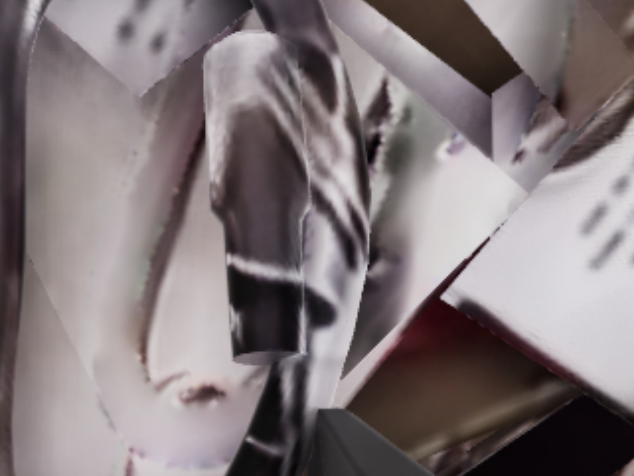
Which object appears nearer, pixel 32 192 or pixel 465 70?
pixel 32 192

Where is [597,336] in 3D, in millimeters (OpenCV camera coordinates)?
(32, 12, 119)

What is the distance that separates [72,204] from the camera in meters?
0.109

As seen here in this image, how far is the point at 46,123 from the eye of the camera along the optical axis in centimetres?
10.8

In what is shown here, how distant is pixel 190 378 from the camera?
4.35 inches

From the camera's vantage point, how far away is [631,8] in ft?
0.359

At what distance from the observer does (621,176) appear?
0.115 meters

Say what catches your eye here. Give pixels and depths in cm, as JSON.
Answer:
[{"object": "carabiner", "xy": [299, 162], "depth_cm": 9.3}]

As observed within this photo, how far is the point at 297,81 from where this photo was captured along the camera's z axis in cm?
9.6

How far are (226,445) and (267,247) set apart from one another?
0.107 feet

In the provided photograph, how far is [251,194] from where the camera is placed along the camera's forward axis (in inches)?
3.53

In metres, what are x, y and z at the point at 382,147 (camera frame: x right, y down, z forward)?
(0.007, -0.010, 0.113)

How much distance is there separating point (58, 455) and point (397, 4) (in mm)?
76

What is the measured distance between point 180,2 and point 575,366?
0.206 feet

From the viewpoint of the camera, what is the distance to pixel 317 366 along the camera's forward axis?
0.090 metres
